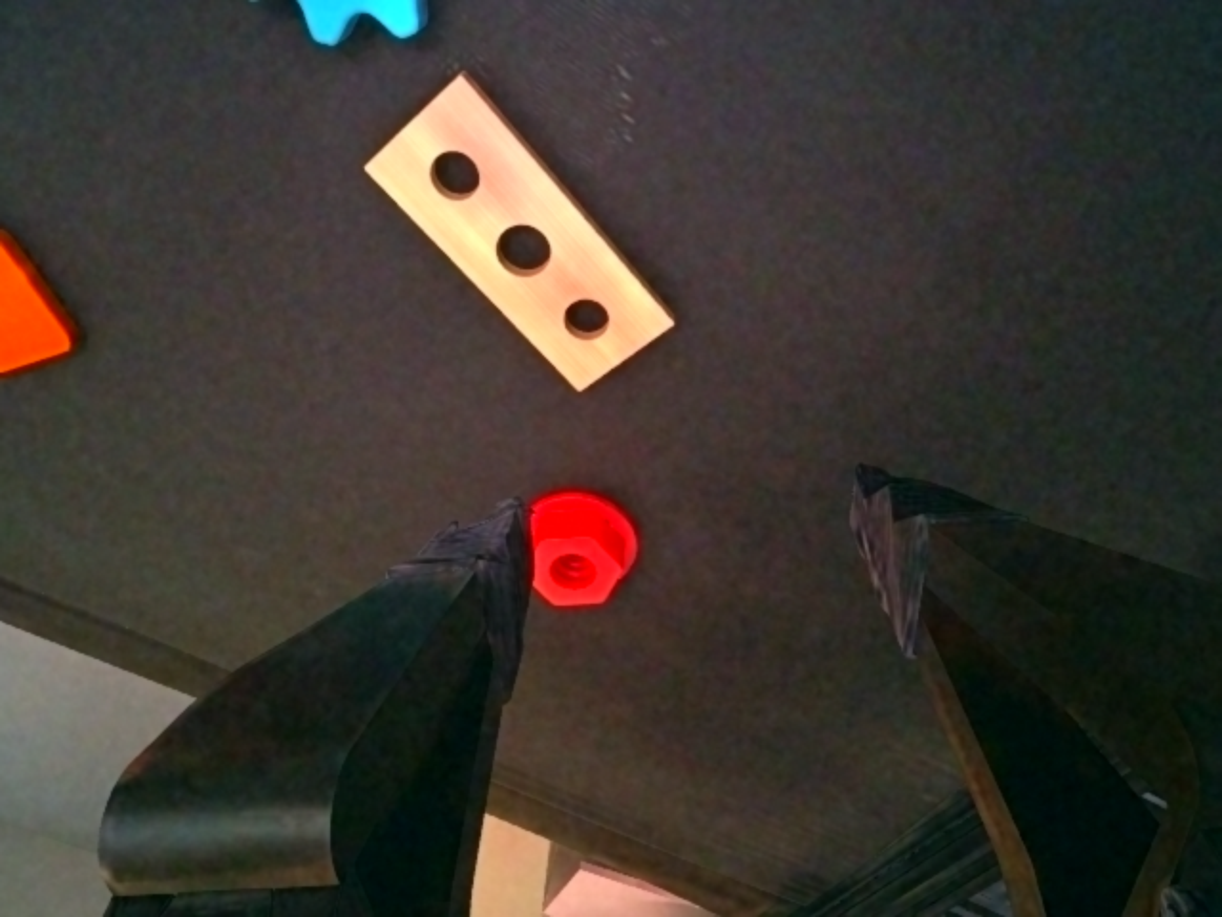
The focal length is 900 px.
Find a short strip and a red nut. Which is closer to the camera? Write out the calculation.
Short strip: at (529, 201), depth ≈ 19.4 cm
Red nut: at (600, 520), depth ≈ 24.3 cm
Depths: 19.4 < 24.3
Closer to the camera: short strip
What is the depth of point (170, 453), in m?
0.24
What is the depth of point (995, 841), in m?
0.11
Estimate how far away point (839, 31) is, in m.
0.18
